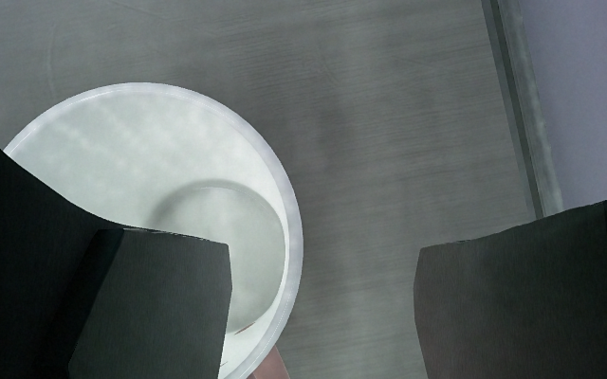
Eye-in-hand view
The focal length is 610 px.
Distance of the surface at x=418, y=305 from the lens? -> Close to 11.0 cm.
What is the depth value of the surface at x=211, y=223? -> I'd estimate 25.5 cm.
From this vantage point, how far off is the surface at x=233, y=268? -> It's about 25.3 cm away.
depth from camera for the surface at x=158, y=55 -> The surface at x=158, y=55 sits about 27.2 cm away.
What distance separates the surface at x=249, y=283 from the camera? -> It's roughly 25.1 cm from the lens.
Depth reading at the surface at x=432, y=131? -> About 26.2 cm.
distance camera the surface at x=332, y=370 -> 25.1 cm, roughly.
